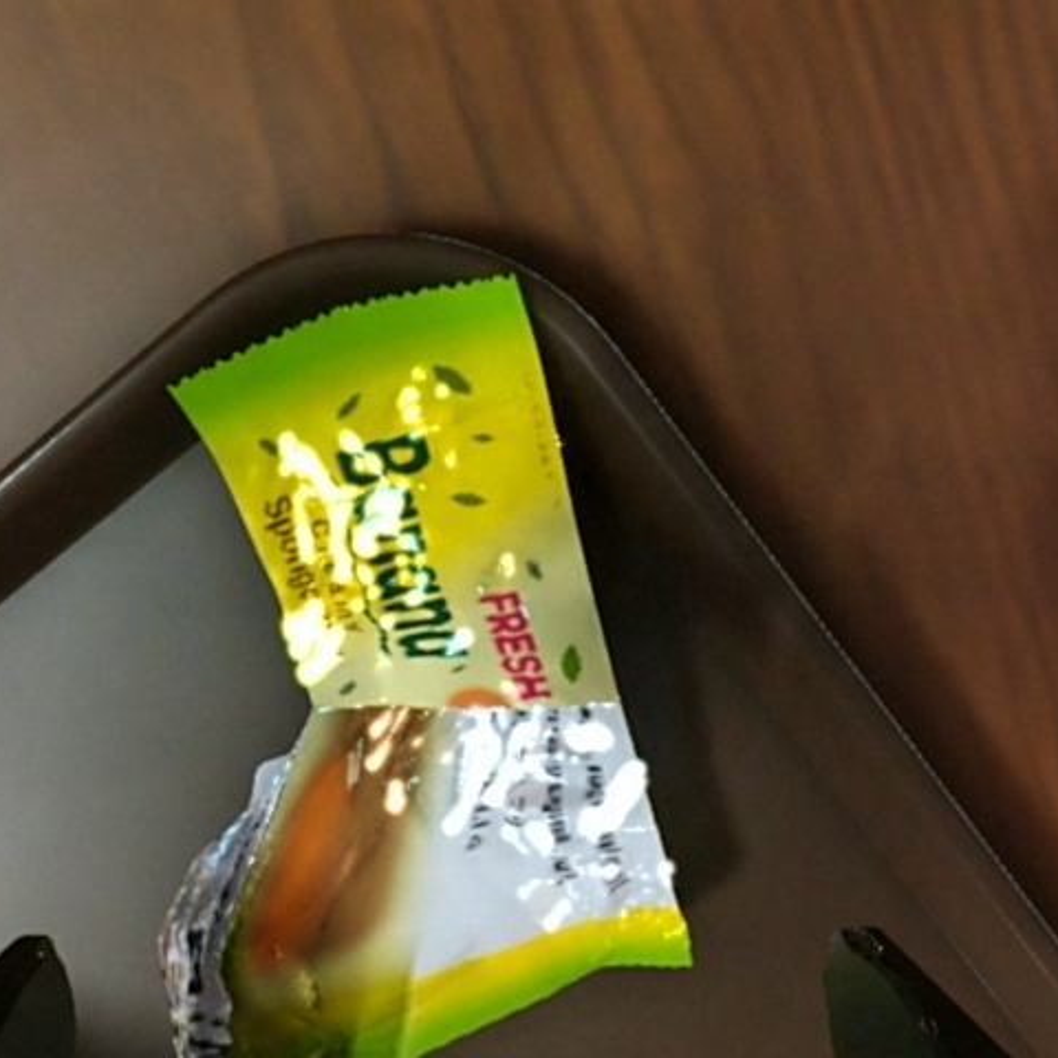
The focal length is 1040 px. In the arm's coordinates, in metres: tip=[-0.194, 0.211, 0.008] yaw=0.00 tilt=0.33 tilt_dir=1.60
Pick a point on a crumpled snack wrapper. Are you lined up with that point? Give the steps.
Crumpled snack wrapper: at (486, 856)
Going straight down, the gripper lands at: (476, 700)
Error right in the picture ≈ 0.001 m
Error up in the picture ≈ -0.031 m
Picture right, in the arm's axes = (cos(yaw), sin(yaw)) = (cos(0.00), sin(0.00)) = (1.000, 0.000)
Picture up, in the arm's axes = (-sin(yaw), cos(yaw)) = (0.000, 1.000)
Move = error right × picture right + error up × picture up = 0.001 × (1.000, 0.000) + (-0.031) × (0.000, 1.000) = (0.001, -0.031) m
Goal = tip + move = (-0.194, 0.211) + (0.001, -0.031) = (-0.193, 0.180) m
Length of the move = √(0.001² + (-0.031)²) = 0.031 m
Lined up (within 0.02 m)? 0.031 ≥ 0.02, so no
